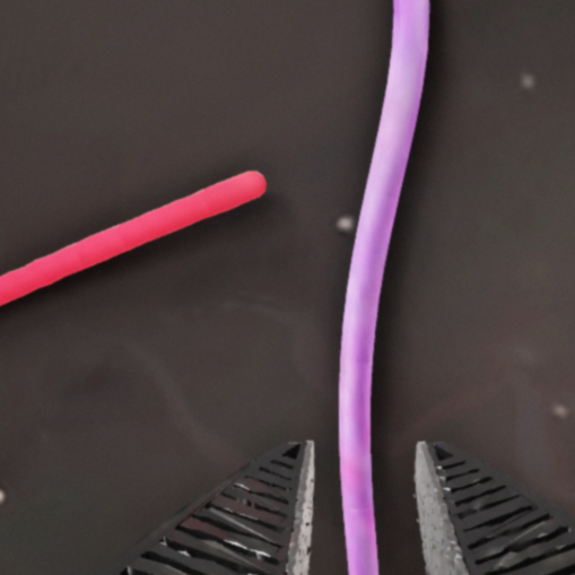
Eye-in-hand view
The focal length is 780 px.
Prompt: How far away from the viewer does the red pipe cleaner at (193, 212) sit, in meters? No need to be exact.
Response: 0.15 meters

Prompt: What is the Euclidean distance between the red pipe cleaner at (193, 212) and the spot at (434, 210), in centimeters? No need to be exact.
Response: 5 centimeters

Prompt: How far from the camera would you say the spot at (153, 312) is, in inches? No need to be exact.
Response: 6 inches

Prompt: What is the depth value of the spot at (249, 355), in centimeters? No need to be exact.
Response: 16 centimeters

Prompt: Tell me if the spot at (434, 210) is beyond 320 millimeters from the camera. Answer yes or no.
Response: No

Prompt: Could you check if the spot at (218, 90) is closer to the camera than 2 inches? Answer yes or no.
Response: No

